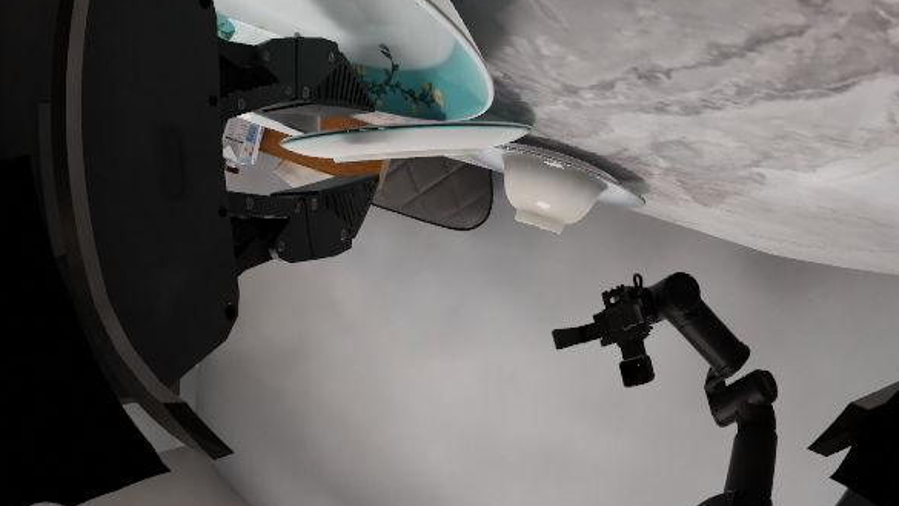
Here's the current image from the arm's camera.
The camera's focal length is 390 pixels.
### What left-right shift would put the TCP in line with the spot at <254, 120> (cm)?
Left: 17.8 cm

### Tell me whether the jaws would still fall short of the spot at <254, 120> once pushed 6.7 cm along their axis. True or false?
True

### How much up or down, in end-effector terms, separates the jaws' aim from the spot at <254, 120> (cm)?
Up: 2.8 cm

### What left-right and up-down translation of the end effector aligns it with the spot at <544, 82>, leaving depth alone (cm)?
Right: 10.2 cm; up: 3.2 cm

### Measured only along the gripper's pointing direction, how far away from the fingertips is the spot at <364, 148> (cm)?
Approx. 1.4 cm

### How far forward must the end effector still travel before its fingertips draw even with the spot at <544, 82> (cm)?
Approx. 1.1 cm

